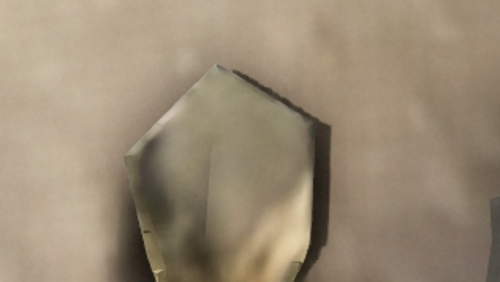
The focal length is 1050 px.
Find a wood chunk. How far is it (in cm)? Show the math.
Pixel: (190, 205)
Opposite edges: (142, 237), (313, 194)
Span in the image = √((313 - 142)² + (237 - 194)²) = 176 px
Real span ≈ 2.0 cm
Distance = focal length · real span / span in the image = 1050 · 2.0 / 176 = 11.9 cm
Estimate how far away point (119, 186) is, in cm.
12.8
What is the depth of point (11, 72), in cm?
13.0
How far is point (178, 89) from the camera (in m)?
0.130
